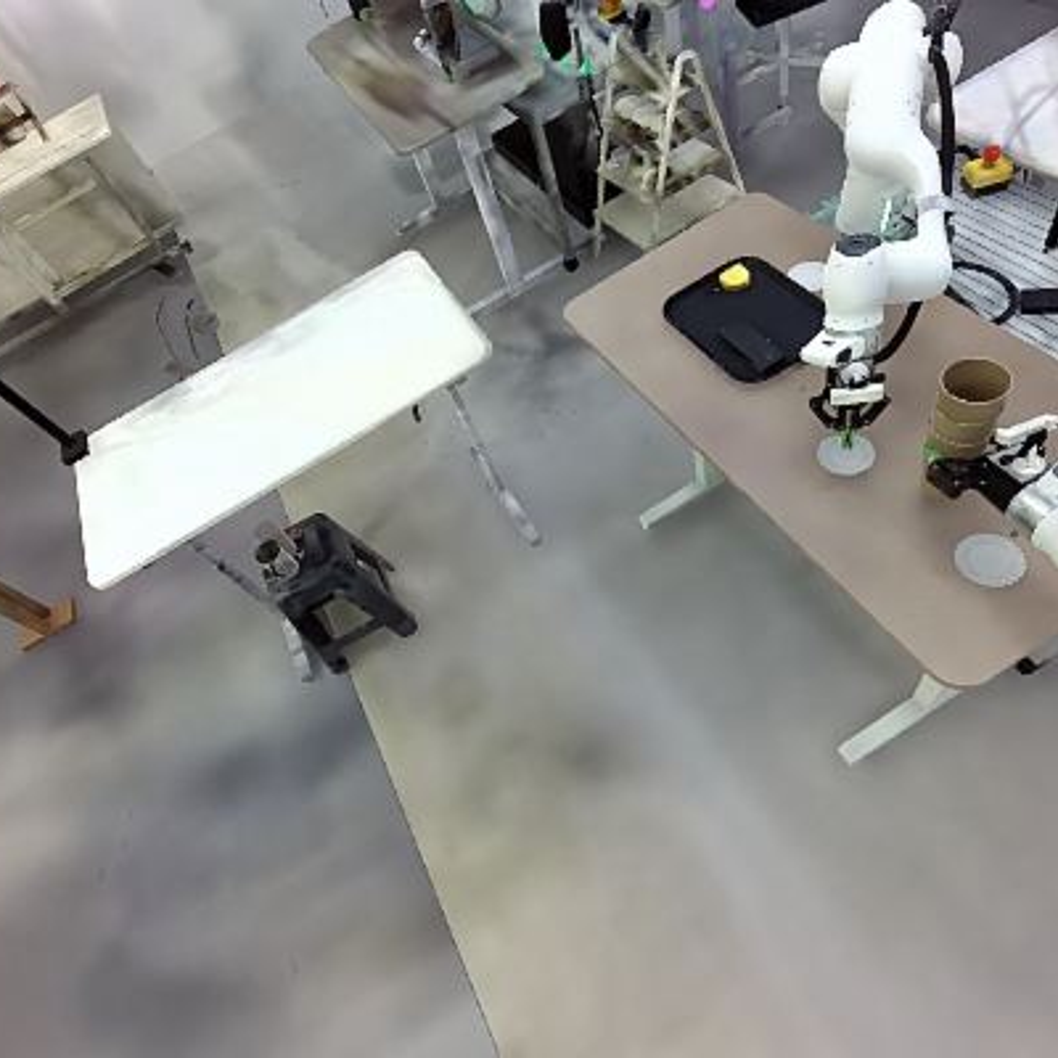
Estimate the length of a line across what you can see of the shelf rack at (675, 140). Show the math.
Physical size ≈ 52.8 cm
Edge pixels: (595, 169), (721, 124)
Size in the image = √((721 − 595)² + (169 − 124)²) = 134 px
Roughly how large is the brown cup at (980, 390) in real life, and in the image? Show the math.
Physical size ≈ 10.2 cm
Edge pixels: (939, 390), (1009, 390)
Size in the image = 1009 − 939 = 70 px
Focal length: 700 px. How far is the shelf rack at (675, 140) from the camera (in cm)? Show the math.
Distance from the camera = focal length × physical size / size in the image = 700 × 52.8 / 134 = 275.8 cm
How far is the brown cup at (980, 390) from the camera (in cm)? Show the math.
Distance from the camera = focal length × physical size / size in the image = 700 × 10.2 / 70 = 102.0 cm
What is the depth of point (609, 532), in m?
2.424
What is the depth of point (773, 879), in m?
1.754
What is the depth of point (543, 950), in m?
1.811
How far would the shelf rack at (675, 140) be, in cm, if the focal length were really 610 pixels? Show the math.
Distance from the camera = focal length × physical size / size in the image = 610 × 52.8 / 134 = 240.4 cm
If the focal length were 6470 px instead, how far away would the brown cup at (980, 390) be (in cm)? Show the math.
Distance from the camera = focal length × physical size / size in the image = 6470 × 10.2 / 70 = 942.8 cm
